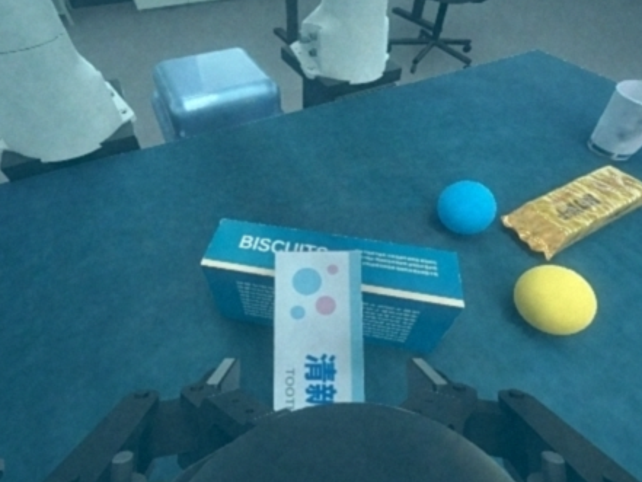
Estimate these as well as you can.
Of the blue ball at pixel <463, 208> and the yellow ball at pixel <542, 291>, the one sitting further away is the blue ball.
Between the point at <641, 427> and the white cup at pixel <620, 120>, the one closer to the camera is the point at <641, 427>.
In this image, the depth of the gold cookie pack at pixel <620, 197> is roughly 41 centimetres.
The distance between the lens and the point at <246, 415> is 10 centimetres.
The point at <468, 235> appears at a camera distance of 41 centimetres.
